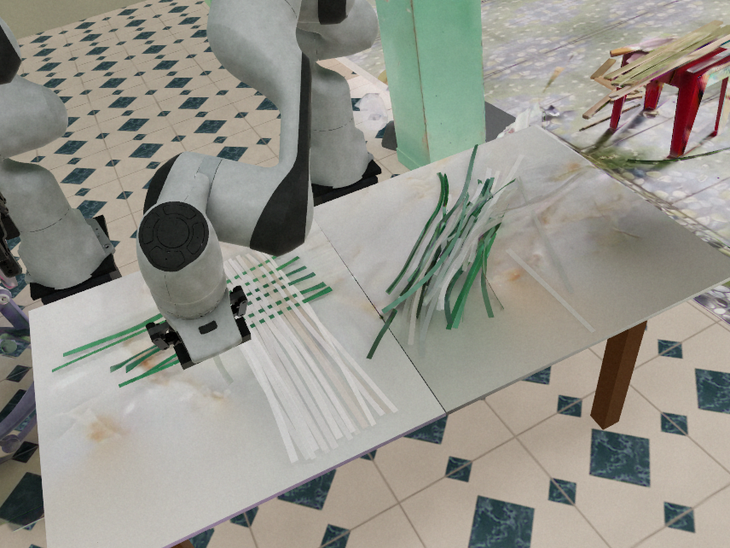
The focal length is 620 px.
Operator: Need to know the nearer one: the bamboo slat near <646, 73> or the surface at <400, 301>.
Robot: surface at <400, 301>
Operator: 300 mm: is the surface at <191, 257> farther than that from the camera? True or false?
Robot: True.
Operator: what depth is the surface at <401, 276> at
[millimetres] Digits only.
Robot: 1172
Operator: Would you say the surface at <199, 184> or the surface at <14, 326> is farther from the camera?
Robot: surface at <14, 326>
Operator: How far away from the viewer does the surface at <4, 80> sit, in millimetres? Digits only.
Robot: 794
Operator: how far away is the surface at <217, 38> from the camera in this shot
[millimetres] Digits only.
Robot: 743
